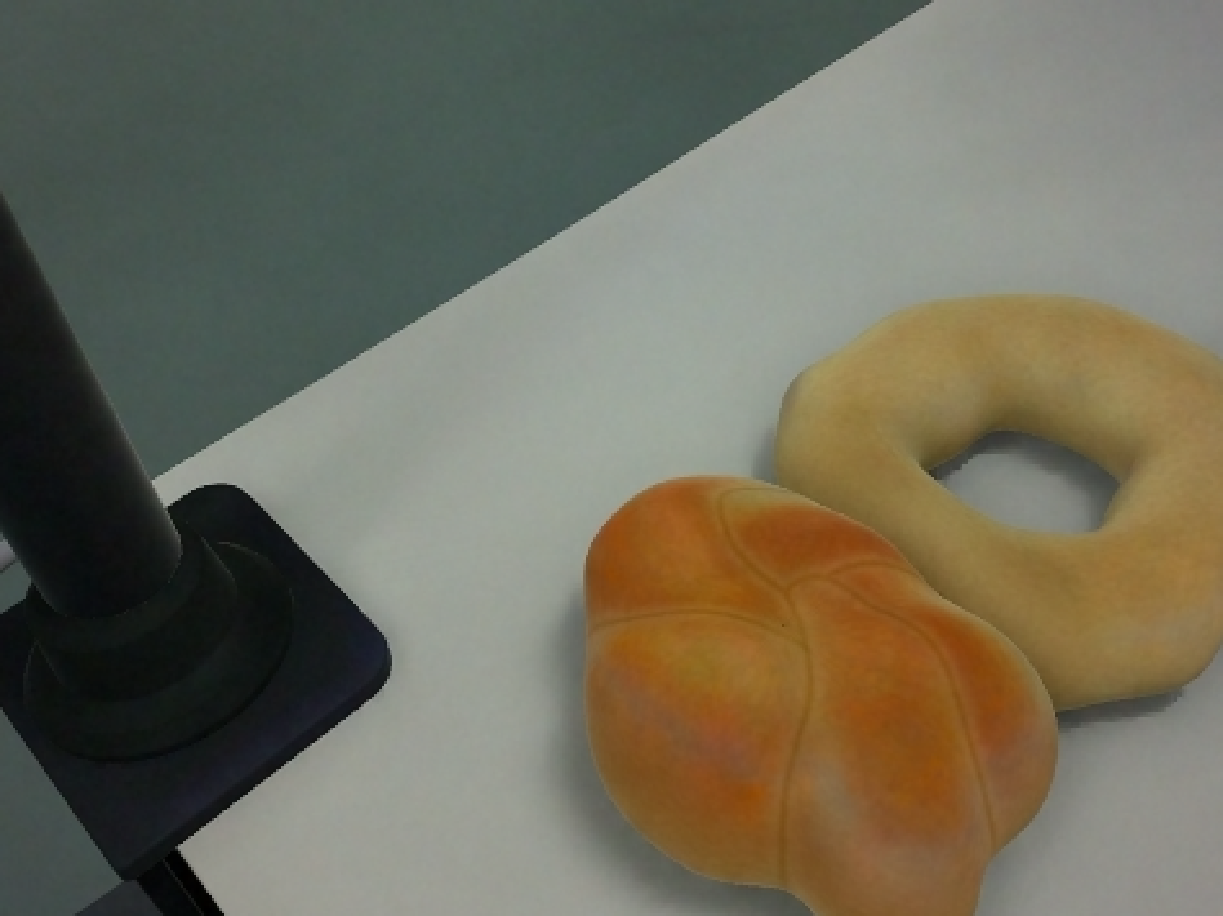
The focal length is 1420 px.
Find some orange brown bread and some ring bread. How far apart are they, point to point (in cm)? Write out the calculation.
Orange brown bread: at (739, 599), depth ≈ 25.1 cm
Ring bread: at (1121, 602), depth ≈ 26.4 cm
Gap in the image plane ≈ 7.2 cm
Depth gap = 26.4 - 25.1 = 1.3 cm
Distance = √(gap in the image plane² + depth gap²) = √(7.2² + 1.3²) = 7.3 cm
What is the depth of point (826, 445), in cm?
29.8
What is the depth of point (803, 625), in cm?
24.8
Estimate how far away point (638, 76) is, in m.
1.789
